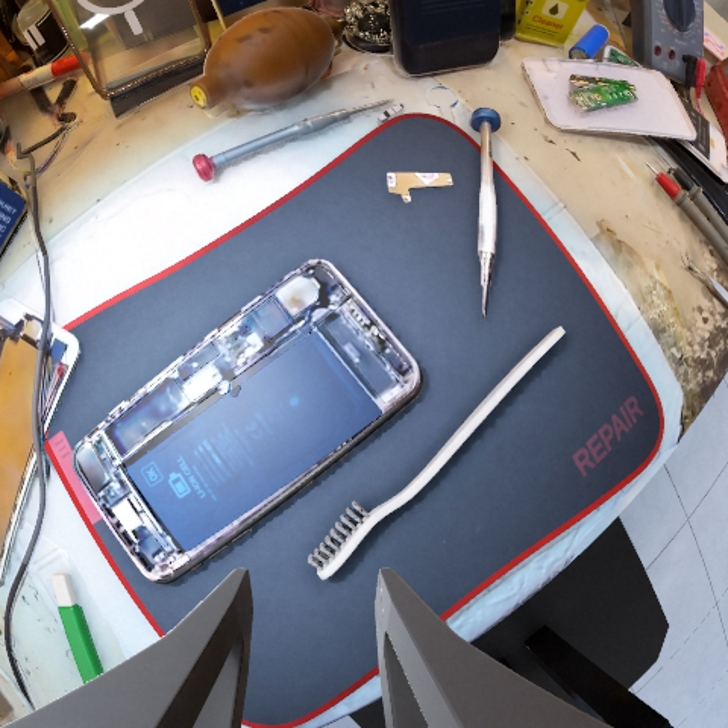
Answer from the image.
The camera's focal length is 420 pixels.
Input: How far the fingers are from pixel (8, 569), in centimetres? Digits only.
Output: 20.2
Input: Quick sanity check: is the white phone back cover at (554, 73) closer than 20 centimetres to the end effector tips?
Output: no
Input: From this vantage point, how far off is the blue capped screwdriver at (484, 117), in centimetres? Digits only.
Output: 19.5
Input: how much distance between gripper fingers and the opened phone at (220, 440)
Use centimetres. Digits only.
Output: 9.8
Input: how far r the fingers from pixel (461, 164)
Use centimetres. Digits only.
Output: 21.2
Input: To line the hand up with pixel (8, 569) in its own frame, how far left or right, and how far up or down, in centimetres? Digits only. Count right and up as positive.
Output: (-17.3, -8.3)
